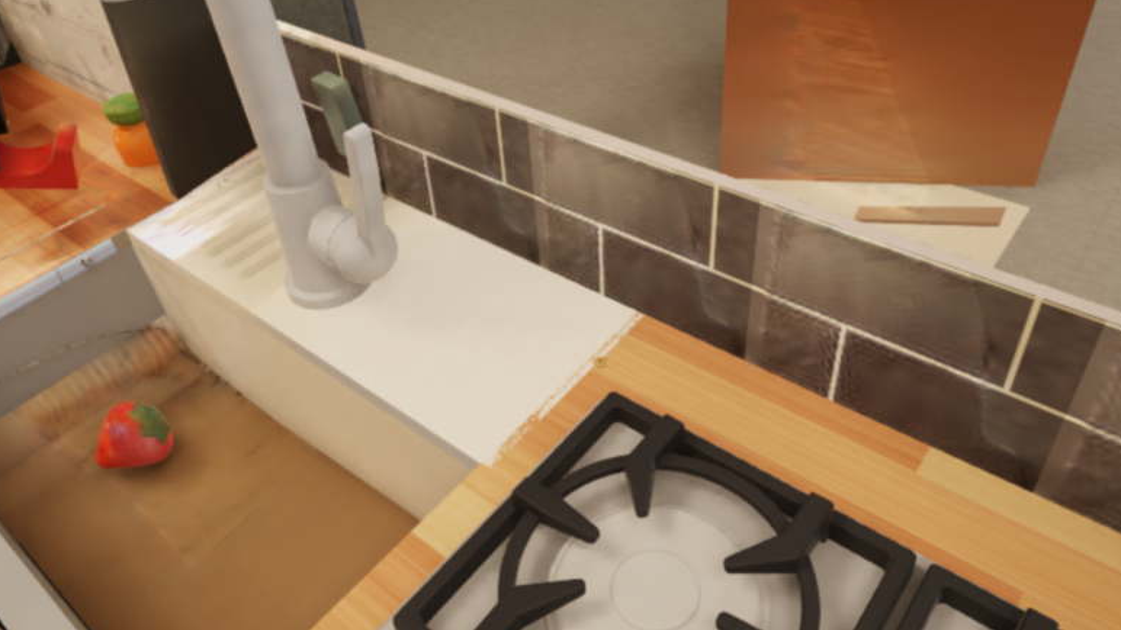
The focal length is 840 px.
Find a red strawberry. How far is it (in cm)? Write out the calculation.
Location: (125, 421)
Opposite edges: (134, 401), (134, 467)
Apparent size = 467 - 401 = 66 px
Real size: about 4.0 cm
Distance from the camera = focal length * real size / apparent size = 840 * 4.0 / 66 = 50.9 cm
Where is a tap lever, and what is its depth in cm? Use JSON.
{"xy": [378, 253], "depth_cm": 41.6}
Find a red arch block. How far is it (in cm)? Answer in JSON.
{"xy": [45, 164], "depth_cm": 51.2}
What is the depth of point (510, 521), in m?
0.32
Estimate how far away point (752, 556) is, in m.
0.29
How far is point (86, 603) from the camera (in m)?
0.46
